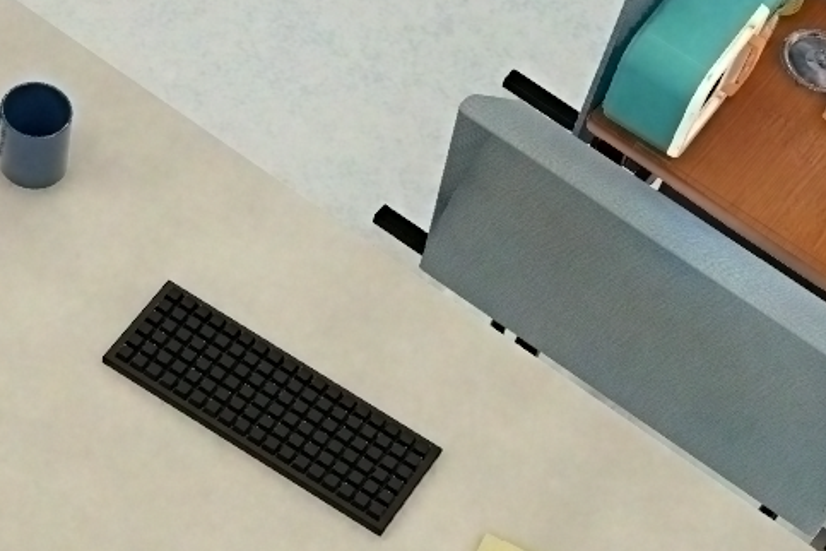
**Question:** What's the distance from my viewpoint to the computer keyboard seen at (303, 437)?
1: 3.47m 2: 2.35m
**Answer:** 2

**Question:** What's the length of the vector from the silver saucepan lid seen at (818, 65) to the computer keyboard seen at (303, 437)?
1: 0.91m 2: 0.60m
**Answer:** 1

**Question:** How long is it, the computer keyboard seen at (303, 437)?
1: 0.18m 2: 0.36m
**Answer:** 2

